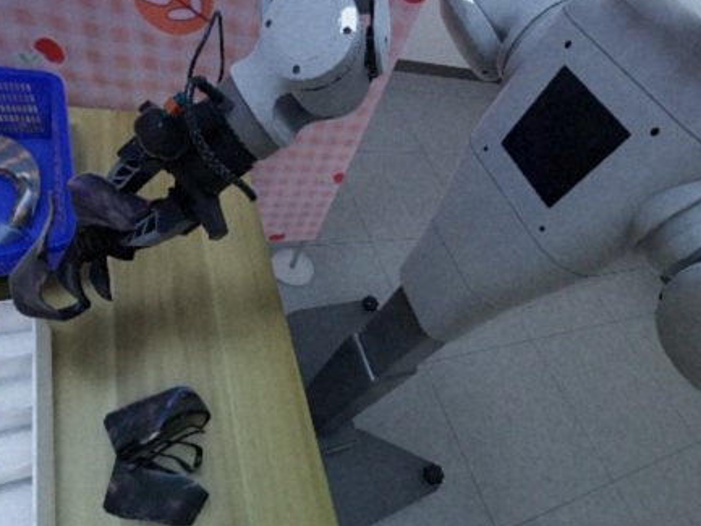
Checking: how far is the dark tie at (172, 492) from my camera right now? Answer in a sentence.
The camera is 16.6in from the dark tie at (172, 492).
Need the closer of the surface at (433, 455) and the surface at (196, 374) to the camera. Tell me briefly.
Closer: the surface at (196, 374)
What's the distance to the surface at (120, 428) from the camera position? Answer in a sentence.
It's 17.9in away.
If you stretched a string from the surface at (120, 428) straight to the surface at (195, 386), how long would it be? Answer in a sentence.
It's about 4.0in.
